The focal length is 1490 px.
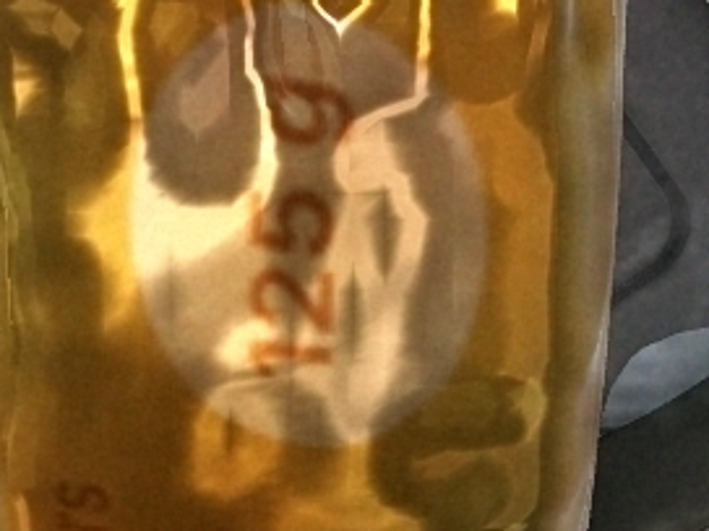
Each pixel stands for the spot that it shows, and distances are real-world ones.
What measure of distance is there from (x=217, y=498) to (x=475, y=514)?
0.068ft

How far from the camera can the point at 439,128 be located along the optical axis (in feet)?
0.340

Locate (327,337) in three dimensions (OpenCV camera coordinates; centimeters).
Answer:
(-0.2, 0.5, 11.0)

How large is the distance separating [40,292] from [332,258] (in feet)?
0.073

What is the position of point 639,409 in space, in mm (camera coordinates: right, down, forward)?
(39, 20, 204)

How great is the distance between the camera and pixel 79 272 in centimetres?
10.9

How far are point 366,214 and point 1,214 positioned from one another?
0.090 ft

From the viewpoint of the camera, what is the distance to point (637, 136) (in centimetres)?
18.9

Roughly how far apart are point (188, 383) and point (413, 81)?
1.14 inches

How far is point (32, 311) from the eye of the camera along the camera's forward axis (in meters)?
0.111

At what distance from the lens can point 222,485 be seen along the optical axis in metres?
0.118

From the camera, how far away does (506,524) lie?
11.9cm

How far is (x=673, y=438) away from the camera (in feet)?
0.657

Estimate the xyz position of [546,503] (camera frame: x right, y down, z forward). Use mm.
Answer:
(16, 19, 120)

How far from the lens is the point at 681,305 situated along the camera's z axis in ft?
0.652

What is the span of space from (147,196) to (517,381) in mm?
31

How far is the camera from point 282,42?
0.105 metres
